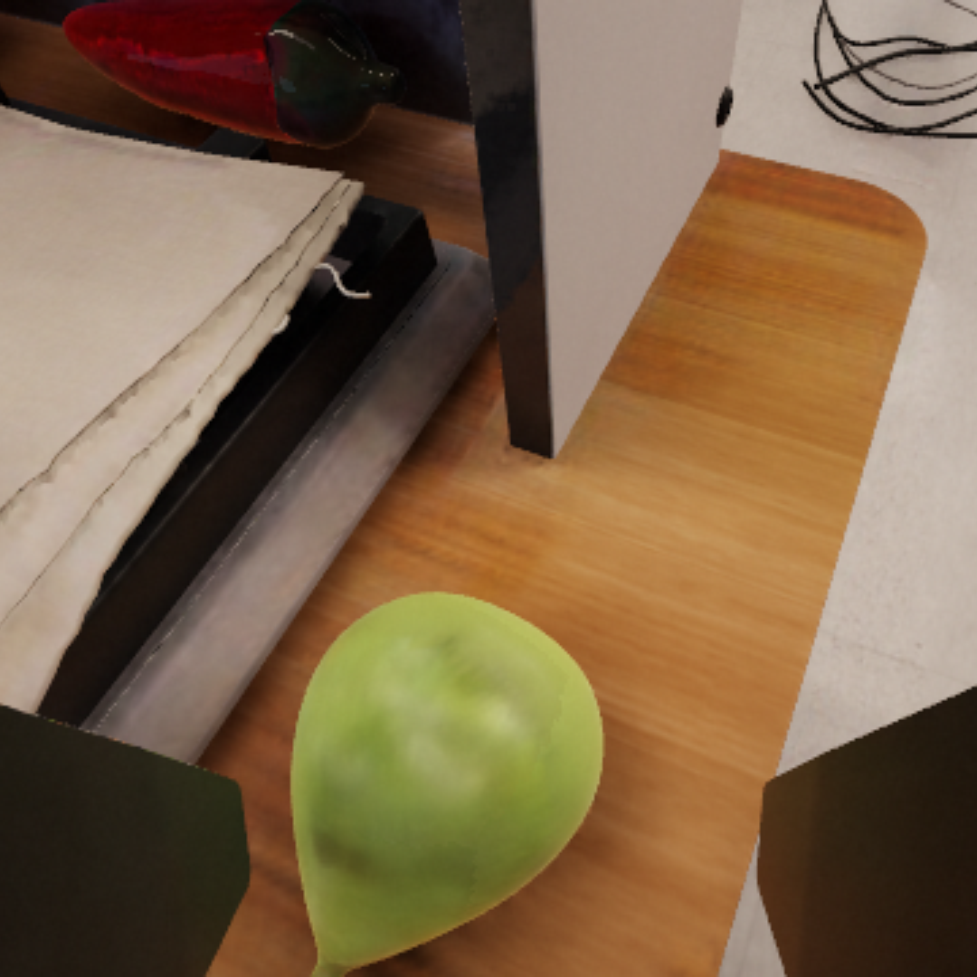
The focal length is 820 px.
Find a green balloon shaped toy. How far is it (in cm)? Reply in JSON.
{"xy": [424, 763], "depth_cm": 8.0}
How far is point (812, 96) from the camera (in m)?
1.141
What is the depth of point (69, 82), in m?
0.219
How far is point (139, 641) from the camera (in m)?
0.112
